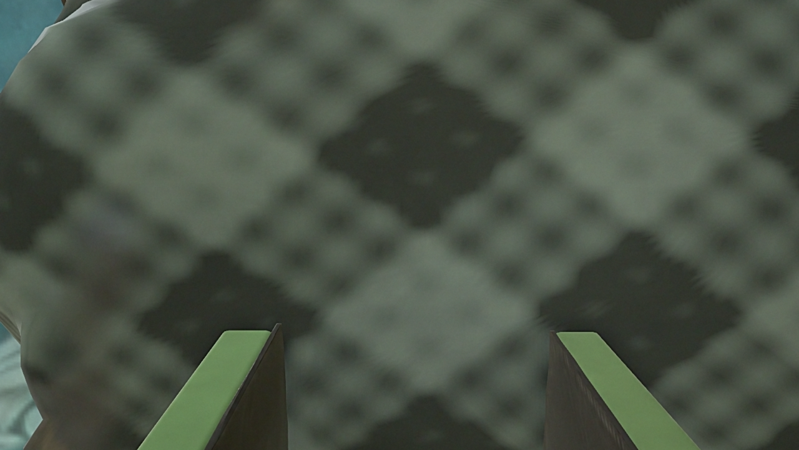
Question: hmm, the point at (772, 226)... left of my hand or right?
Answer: right

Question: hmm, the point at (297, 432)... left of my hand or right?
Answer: left

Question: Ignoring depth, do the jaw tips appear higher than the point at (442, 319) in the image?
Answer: no

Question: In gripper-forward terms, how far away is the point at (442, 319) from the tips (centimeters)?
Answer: roughly 0.5 centimeters

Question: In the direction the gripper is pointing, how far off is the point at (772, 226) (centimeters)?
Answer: roughly 0.6 centimeters

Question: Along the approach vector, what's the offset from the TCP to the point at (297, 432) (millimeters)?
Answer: roughly 9 millimeters

